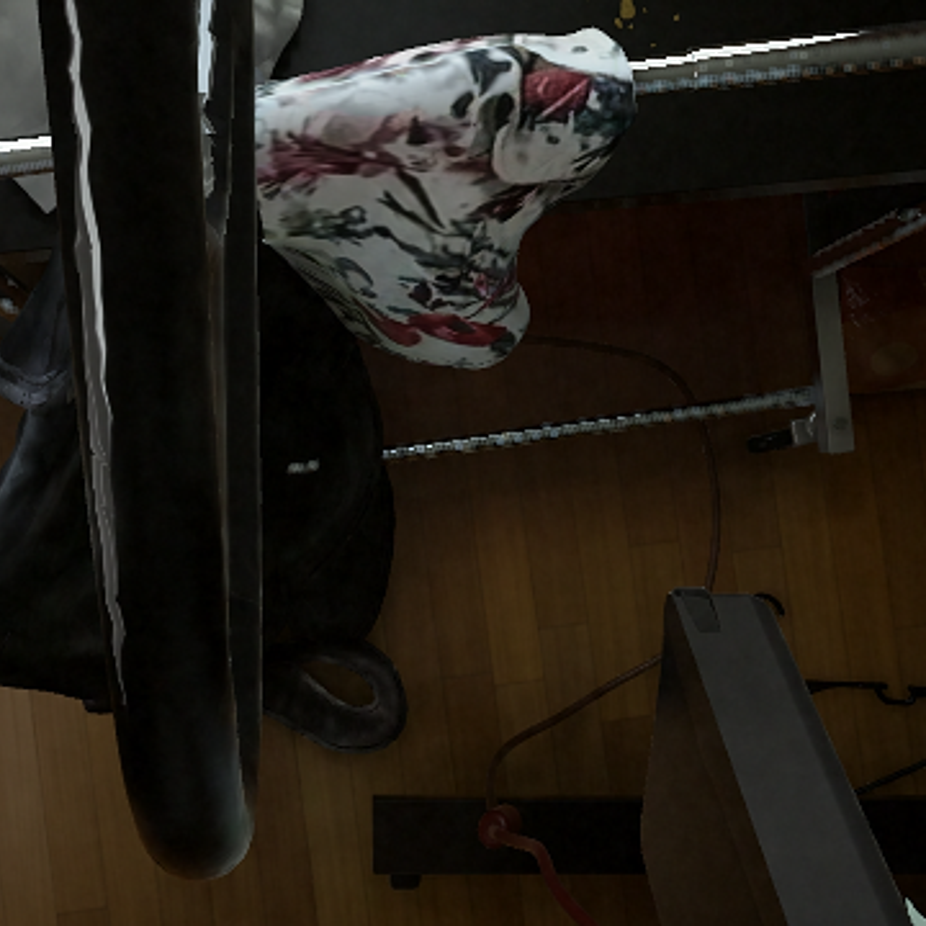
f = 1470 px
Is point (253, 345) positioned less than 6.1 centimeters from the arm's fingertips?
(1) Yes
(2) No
1

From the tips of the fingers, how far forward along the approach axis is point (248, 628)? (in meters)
0.011 meters.

